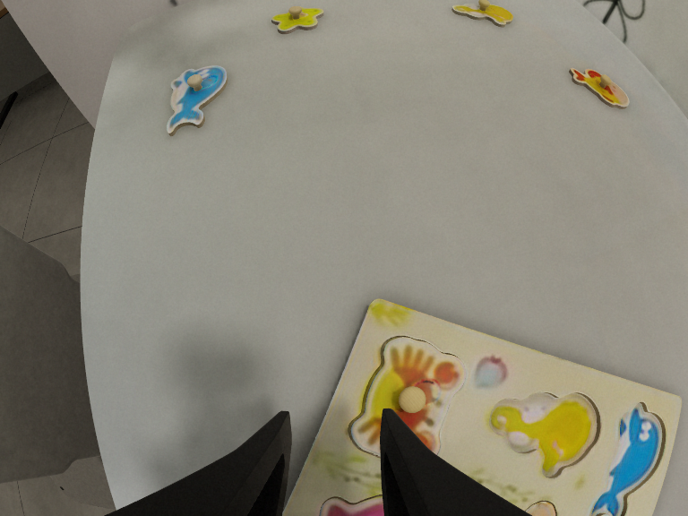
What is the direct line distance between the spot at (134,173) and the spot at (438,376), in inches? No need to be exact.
9 in
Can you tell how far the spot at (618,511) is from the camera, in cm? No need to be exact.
12 cm
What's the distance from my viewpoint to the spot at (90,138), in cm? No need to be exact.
120 cm
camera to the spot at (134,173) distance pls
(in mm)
206 mm
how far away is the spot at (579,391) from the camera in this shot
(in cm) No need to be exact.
14 cm
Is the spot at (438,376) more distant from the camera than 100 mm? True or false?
True
